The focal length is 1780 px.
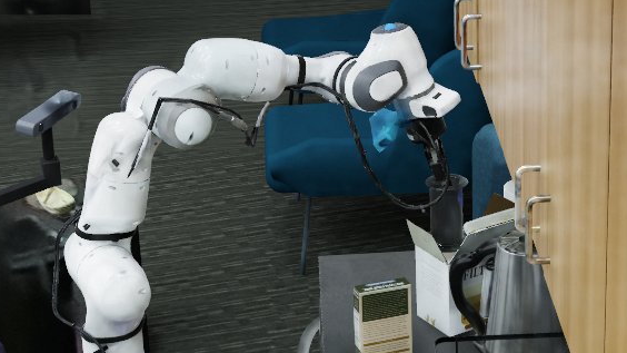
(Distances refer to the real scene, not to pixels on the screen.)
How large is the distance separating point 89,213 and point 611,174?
4.414 ft

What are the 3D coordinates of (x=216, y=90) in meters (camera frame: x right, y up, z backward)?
(-0.170, 0.150, -3.114)

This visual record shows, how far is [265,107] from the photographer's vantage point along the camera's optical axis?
10.739ft

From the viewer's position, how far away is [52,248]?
4.846 metres

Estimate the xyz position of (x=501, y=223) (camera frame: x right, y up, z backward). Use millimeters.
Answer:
(372, -92, -3505)

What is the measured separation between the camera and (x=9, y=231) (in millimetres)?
4907

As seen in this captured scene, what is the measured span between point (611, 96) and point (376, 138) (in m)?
1.378

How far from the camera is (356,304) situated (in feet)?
10.817

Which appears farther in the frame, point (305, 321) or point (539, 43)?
point (305, 321)

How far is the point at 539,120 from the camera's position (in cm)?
254.8

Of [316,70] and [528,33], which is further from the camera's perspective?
[316,70]

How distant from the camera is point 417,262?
137.83 inches

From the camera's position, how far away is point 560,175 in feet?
7.758

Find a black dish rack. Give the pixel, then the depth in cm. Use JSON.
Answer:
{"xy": [458, 339], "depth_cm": 320.9}

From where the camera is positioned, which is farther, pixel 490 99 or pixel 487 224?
pixel 487 224

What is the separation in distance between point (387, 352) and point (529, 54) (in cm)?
90.4

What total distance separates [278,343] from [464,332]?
5.993ft

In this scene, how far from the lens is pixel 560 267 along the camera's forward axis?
2410 mm
